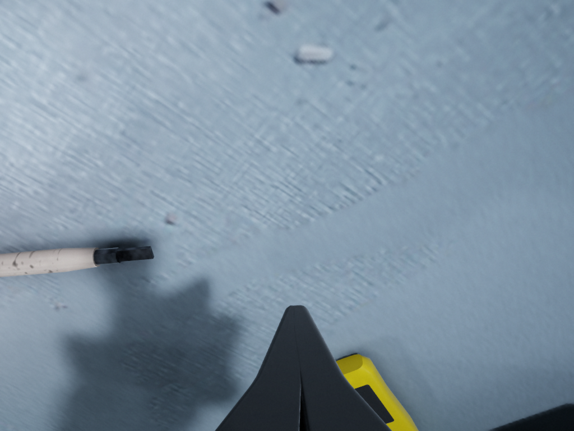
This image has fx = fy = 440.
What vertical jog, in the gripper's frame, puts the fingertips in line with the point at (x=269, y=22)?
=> 5.4 centimetres up
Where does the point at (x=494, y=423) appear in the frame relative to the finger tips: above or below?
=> below
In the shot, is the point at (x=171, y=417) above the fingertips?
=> no
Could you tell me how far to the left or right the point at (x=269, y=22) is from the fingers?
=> 0.9 centimetres to the left
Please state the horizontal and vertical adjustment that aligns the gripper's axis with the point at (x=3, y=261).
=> 15.3 centimetres to the left; 6.2 centimetres down
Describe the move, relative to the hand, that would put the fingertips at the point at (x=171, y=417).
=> 8.7 centimetres to the left; 21.5 centimetres down; 11.9 centimetres forward
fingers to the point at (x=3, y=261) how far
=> 19.6 centimetres
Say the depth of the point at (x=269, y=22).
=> 18.0 centimetres
